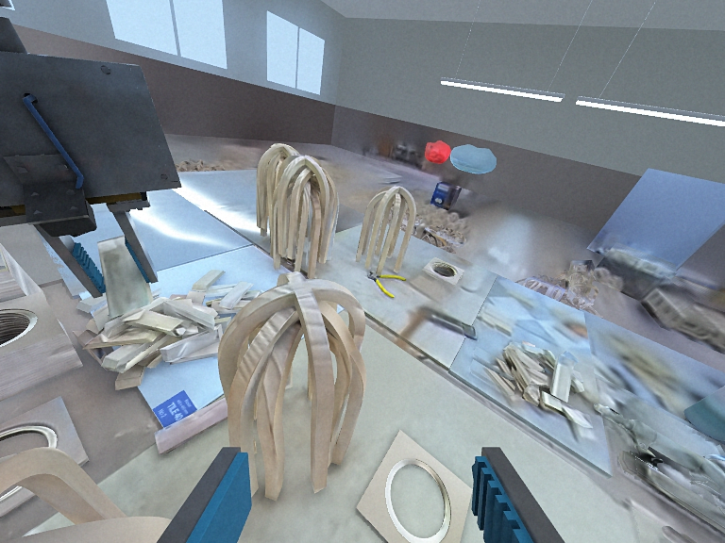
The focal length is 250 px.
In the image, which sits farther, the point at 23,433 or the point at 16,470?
the point at 23,433

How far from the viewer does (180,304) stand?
1.438 ft

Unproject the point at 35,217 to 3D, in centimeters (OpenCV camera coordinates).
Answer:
(-20.4, -3.4, 15.4)

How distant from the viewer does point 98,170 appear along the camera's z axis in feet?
0.59

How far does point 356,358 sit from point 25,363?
0.48 meters

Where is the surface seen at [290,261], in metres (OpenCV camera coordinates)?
(-0.201, -0.028, 0.688)

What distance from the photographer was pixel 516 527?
0.200ft

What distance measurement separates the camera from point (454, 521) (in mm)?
327

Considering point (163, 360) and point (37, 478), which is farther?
point (163, 360)

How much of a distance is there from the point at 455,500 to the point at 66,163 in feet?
1.79

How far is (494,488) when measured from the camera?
70 mm

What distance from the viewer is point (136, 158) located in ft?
0.62

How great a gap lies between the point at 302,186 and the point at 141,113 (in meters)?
0.41

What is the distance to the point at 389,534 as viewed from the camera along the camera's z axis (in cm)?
30.5

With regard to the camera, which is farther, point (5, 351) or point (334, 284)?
point (5, 351)

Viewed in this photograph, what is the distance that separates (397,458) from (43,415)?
0.50m

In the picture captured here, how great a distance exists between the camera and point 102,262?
250mm
